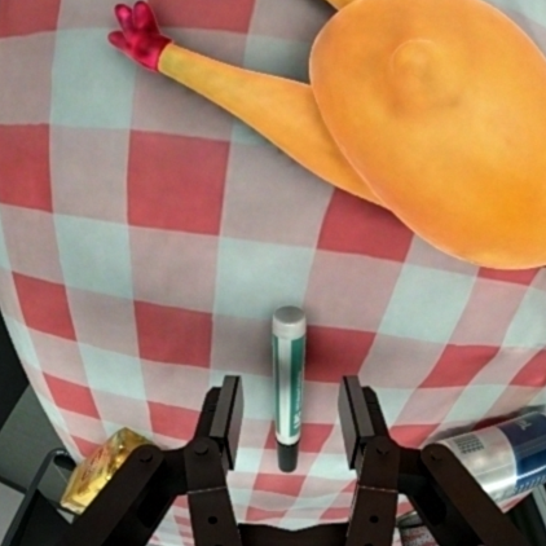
Operator: Find the gripper displacement, left-right and up-down in the camera view, that aligns it with the spot at 5,256.
(A) 15.7 centimeters to the right / 5.5 centimeters down (B) 15.7 centimeters to the left / 5.5 centimeters down (C) 15.7 centimeters to the right / 5.5 centimeters up (D) 15.7 centimeters to the left / 5.5 centimeters up
Robot: D
Operator: Find the gripper displacement, left-right and up-down in the camera view, that aligns it with the spot at 150,259.
(A) 6.2 centimeters to the left / 5.5 centimeters up (B) 6.2 centimeters to the right / 5.5 centimeters down (C) 6.2 centimeters to the right / 5.5 centimeters up (D) 6.2 centimeters to the left / 5.5 centimeters down
Robot: A
Operator: find the forward offset of the spot at 150,259 from the fingertips along the gripper's pointing direction
(A) 2.5 centimeters (B) 1.4 centimeters (C) 4.6 centimeters
Robot: A
